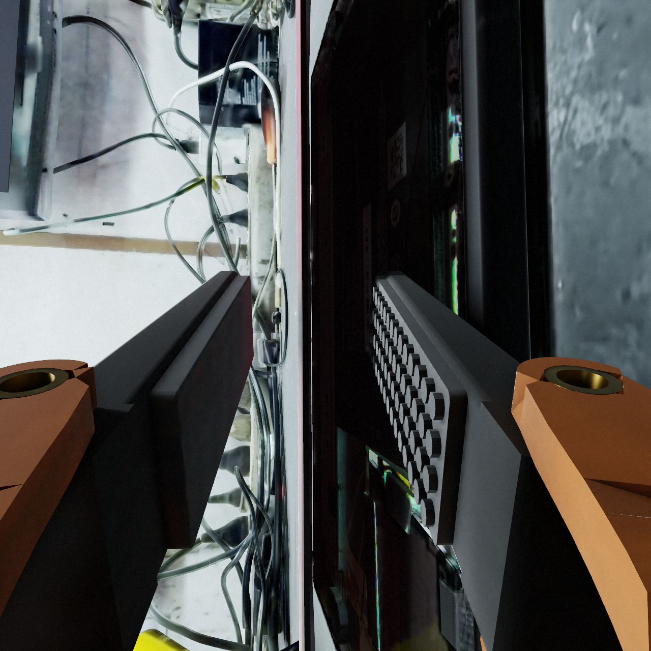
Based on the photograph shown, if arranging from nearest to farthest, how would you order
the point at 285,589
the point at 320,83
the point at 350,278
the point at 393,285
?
the point at 393,285 < the point at 350,278 < the point at 320,83 < the point at 285,589

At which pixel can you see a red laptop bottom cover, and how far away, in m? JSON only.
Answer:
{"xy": [303, 428], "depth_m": 0.103}

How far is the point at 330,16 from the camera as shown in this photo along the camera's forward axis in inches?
10.17

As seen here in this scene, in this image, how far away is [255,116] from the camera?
0.591 m

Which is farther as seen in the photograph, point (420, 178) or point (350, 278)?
point (350, 278)

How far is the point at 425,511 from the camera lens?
5.7 centimetres

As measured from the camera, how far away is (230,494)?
58.2 cm

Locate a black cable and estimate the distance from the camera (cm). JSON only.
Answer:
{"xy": [162, 124], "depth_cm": 58.7}

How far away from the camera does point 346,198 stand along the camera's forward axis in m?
0.212

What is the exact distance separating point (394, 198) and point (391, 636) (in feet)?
0.467

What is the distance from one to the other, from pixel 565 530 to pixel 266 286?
55.6 centimetres

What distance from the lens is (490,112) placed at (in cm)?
10.2

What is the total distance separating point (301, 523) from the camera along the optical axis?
0.104 m

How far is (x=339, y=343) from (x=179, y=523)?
0.560 ft

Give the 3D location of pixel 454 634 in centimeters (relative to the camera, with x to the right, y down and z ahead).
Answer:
(3.1, 7.3, 11.3)

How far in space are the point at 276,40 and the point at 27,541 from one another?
0.662 metres

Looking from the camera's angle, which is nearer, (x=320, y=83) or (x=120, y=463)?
(x=120, y=463)

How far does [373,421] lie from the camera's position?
17.3 centimetres

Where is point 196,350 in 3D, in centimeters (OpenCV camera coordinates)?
(-1.7, 0.3, 6.2)
